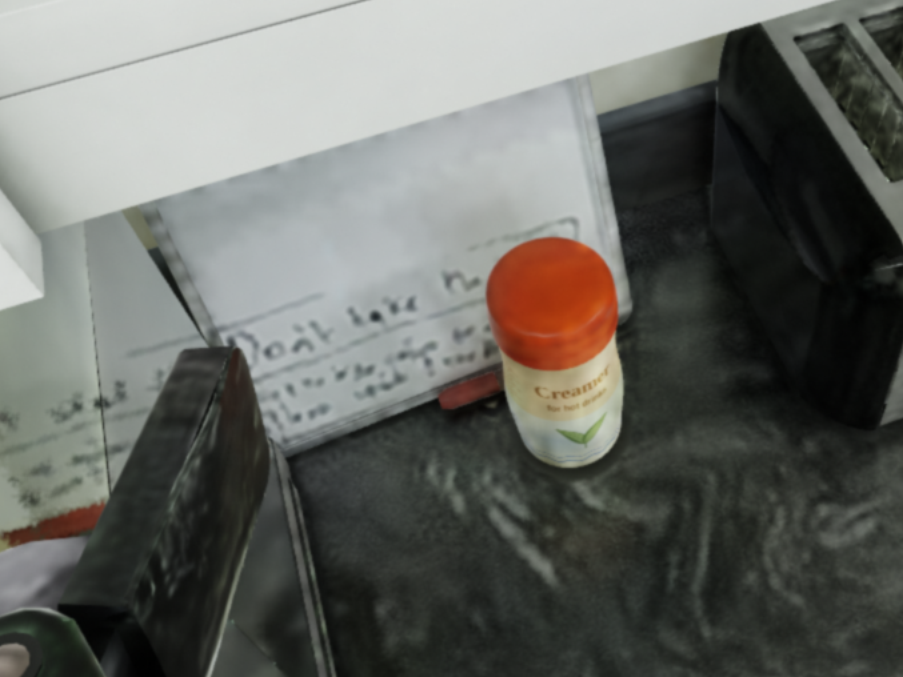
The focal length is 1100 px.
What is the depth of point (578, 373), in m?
0.64
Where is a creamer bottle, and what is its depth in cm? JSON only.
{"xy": [591, 404], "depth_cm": 67.1}
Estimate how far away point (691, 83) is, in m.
0.81
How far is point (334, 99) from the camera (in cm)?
29.1
